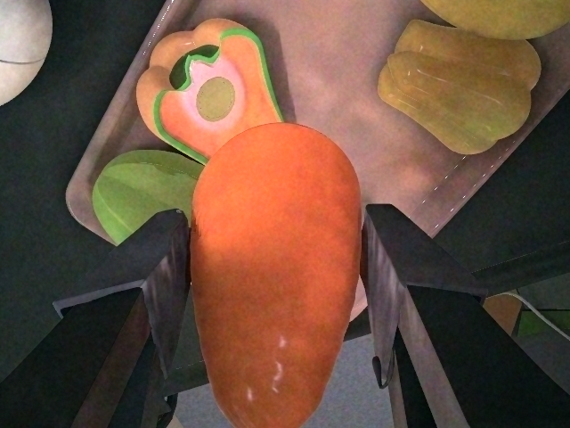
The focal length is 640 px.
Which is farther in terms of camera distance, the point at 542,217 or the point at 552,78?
the point at 542,217

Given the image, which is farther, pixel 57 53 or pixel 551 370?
pixel 551 370

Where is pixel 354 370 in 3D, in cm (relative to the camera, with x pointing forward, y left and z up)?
(147.5, -15.8, -35.8)

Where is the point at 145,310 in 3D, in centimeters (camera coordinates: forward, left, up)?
(10.3, 2.2, -1.5)

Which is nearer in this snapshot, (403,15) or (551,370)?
(403,15)

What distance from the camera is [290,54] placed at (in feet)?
0.81

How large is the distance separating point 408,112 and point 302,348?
0.17 m

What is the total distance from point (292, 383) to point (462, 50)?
17.2 centimetres

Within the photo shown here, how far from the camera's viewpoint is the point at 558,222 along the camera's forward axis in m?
0.31

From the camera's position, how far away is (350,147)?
10.68 inches

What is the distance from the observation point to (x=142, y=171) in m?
0.24

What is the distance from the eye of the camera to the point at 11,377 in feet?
0.27

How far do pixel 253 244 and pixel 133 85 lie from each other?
0.479ft

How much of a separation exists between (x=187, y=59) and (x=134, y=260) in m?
0.12

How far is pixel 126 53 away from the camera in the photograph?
0.789 ft

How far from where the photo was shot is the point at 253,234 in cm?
10.8

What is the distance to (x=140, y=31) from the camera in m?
0.24

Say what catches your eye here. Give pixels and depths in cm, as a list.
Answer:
- yellow toy pepper (433, 69): 23.6 cm
- orange toy food (294, 216): 10.9 cm
